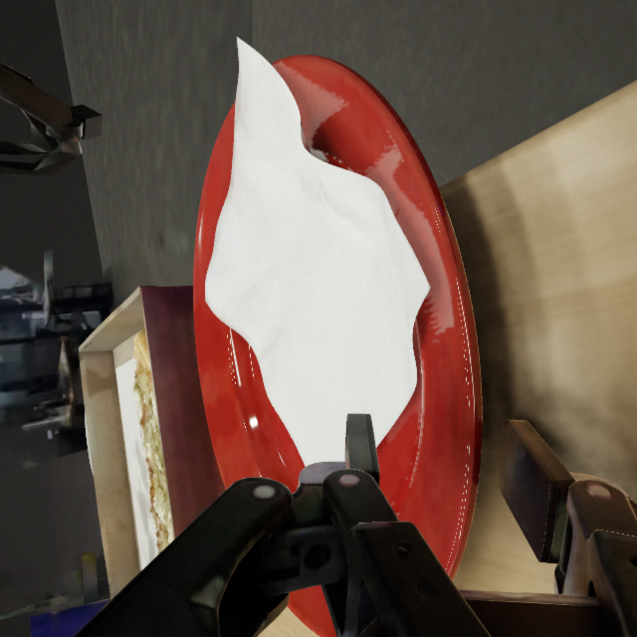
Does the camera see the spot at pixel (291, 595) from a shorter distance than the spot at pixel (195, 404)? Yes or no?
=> Yes
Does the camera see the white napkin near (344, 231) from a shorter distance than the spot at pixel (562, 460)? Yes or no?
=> No
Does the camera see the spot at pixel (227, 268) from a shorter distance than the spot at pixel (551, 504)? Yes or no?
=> No
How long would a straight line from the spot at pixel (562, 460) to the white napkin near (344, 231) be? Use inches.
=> 4.8
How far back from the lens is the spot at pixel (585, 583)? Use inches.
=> 3.9
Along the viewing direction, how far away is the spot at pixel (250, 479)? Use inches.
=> 4.6
